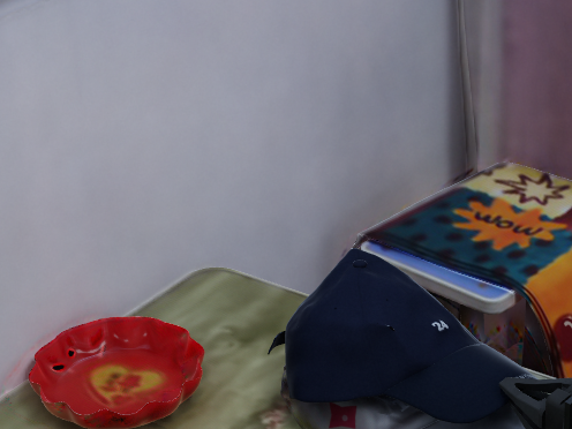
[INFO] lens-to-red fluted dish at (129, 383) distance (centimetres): 169
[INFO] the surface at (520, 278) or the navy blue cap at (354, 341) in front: navy blue cap at (354, 341)
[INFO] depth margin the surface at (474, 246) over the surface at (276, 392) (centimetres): 39
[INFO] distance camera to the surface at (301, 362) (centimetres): 159
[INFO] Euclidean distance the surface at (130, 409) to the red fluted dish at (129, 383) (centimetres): 5
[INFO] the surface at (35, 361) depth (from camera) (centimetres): 169
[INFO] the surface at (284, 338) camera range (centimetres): 169
